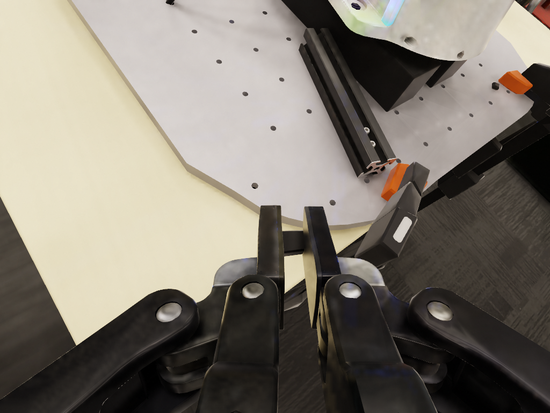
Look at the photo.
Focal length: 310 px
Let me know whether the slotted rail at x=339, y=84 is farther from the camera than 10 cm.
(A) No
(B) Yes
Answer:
B
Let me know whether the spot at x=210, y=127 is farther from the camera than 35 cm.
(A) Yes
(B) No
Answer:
B
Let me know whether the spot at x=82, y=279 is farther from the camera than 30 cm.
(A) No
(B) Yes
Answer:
A
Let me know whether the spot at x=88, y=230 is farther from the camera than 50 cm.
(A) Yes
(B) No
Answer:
B
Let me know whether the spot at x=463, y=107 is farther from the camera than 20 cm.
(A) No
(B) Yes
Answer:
B
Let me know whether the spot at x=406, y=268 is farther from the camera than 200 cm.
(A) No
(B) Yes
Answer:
A
